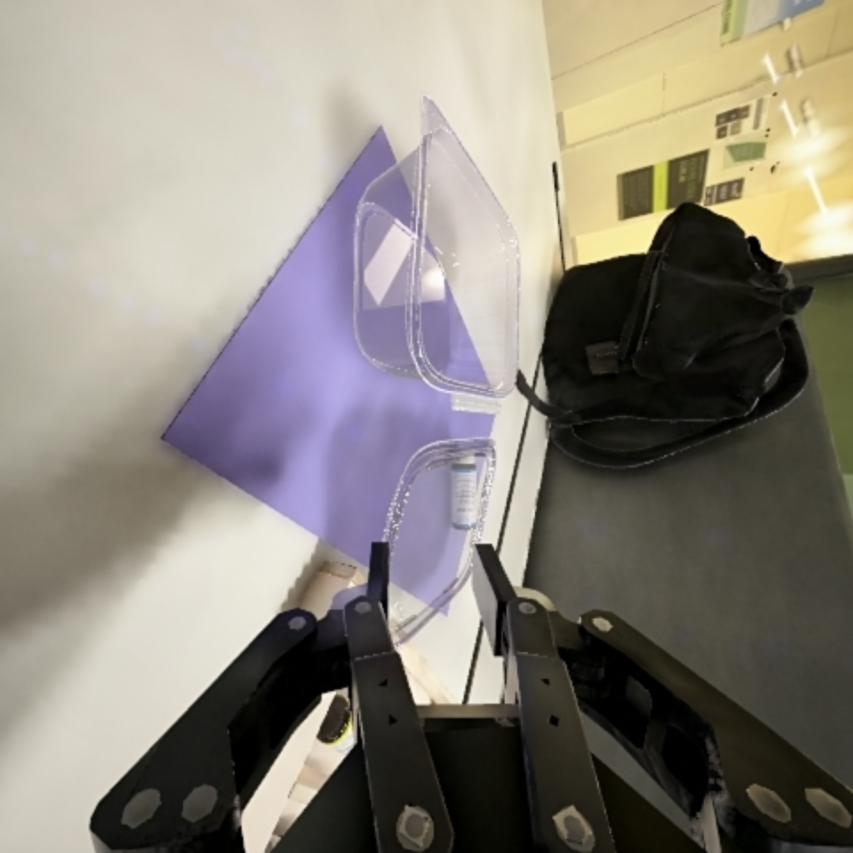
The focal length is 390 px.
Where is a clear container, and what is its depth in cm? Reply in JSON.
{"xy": [471, 315], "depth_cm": 36.2}
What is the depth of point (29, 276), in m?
0.121
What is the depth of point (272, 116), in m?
0.197
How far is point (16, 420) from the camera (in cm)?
12.0
